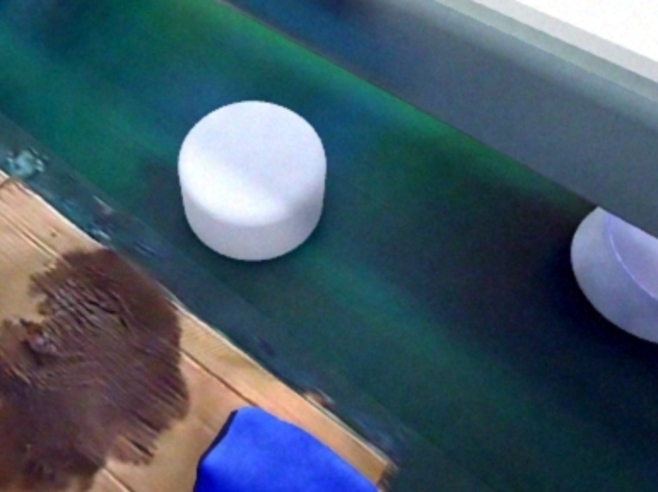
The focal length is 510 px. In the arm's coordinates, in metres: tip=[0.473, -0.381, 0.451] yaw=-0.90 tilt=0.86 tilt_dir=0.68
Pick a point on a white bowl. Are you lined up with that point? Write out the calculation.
White bowl: at (281, 173)
Where the gripper would land if it went straight down: (252, 465)
Offset right in the picture ~ 0.029 m
Offset up in the picture ~ 0.252 m
Picture right, in the arm's axes = (cos(yaw), sin(yaw)) = (cos(-0.90), sin(-0.90)) = (0.622, -0.783)
Picture up, in the arm's axes = (-sin(yaw), cos(yaw)) = (0.783, 0.622)
Move = offset right * picture right + offset up * picture up = 0.029 * (0.622, -0.783) + 0.252 * (0.783, 0.622) = (0.215, 0.134) m
Target = tip + move = (0.473, -0.381) + (0.215, 0.134) = (0.688, -0.247) m
Distance to move = sqrt(0.215**2 + 0.134**2) = 0.253 m
Lined up (within 0.02 m)? 0.253 >= 0.02, so no
